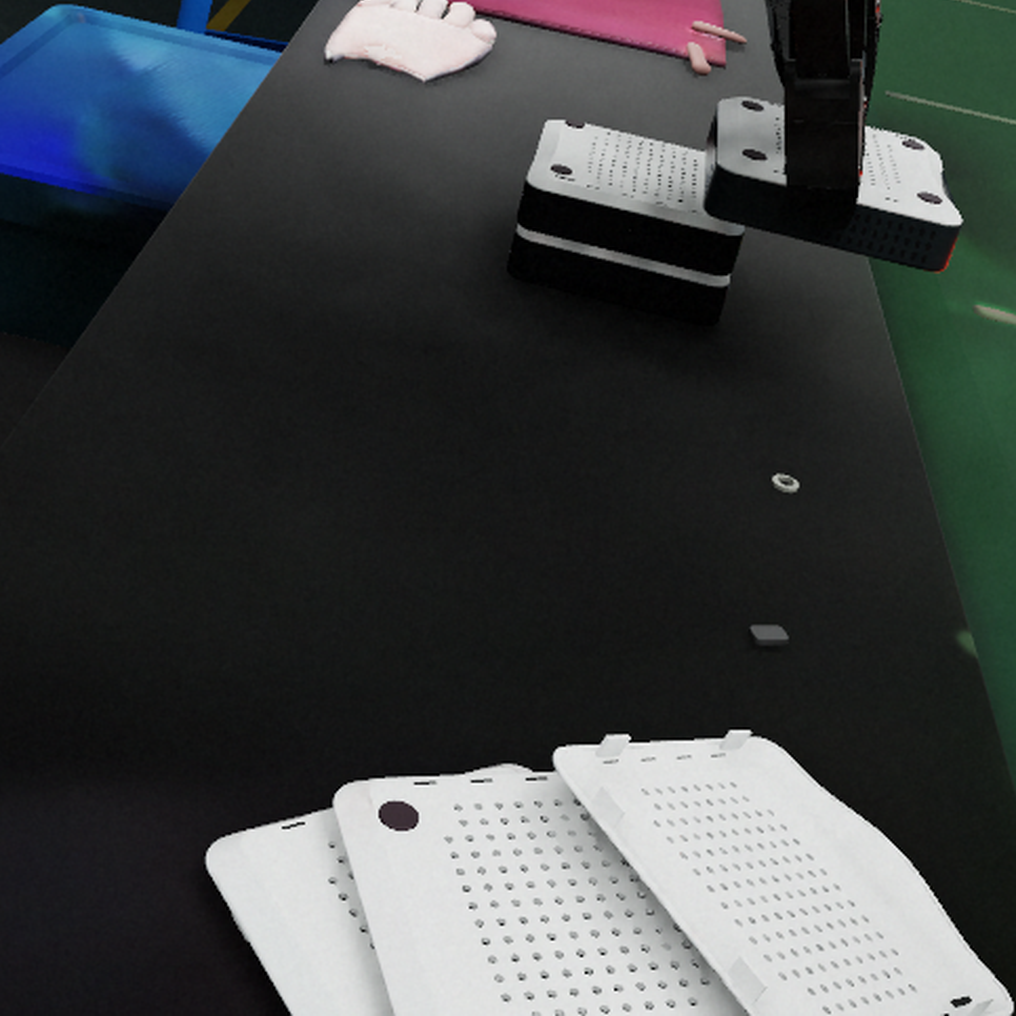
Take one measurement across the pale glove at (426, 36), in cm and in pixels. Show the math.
True span ≈ 9.7 cm
Opposite edges: (342, 19), (490, 50)
Span in pixels = √((490 - 342)² + (50 - 19)²) = 151 px
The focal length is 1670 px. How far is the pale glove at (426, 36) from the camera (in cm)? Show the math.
Distance = focal length × true span / span in pixels = 1670 × 9.7 / 151 = 107.3 cm
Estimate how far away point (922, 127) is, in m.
1.151
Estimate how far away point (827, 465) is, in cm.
68.1
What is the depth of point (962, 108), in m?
1.215
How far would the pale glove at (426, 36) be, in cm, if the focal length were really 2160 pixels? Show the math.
Distance = focal length × true span / span in pixels = 2160 × 9.7 / 151 = 138.8 cm
